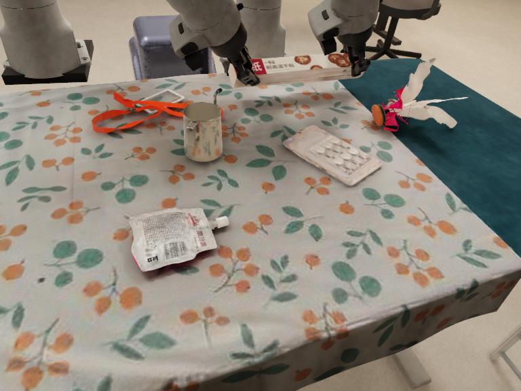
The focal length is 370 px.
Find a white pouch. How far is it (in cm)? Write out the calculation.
Location: (156, 230)
Opposite edges: (131, 246), (217, 224)
Apparent size = √((217 − 131)² + (246 − 224)²) = 89 px
Actual size ≈ 12.3 cm
Distance = focal length × actual size / apparent size = 370 × 12.3 / 89 = 51.1 cm
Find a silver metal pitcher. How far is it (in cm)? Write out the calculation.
Location: (201, 134)
Opposite edges: (202, 101), (202, 161)
Apparent size = 161 − 101 = 60 px
Actual size ≈ 10.6 cm
Distance = focal length × actual size / apparent size = 370 × 10.6 / 60 = 65.4 cm
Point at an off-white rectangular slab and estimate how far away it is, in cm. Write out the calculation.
Location: (306, 140)
Opposite edges: (294, 134), (367, 175)
Apparent size = √((367 − 294)² + (175 − 134)²) = 84 px
Actual size ≈ 16.6 cm
Distance = focal length × actual size / apparent size = 370 × 16.6 / 84 = 73.1 cm
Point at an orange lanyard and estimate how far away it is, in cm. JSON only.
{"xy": [159, 105], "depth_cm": 77.6}
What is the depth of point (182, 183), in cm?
62.5
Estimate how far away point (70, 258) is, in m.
0.50
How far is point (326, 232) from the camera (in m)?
0.57
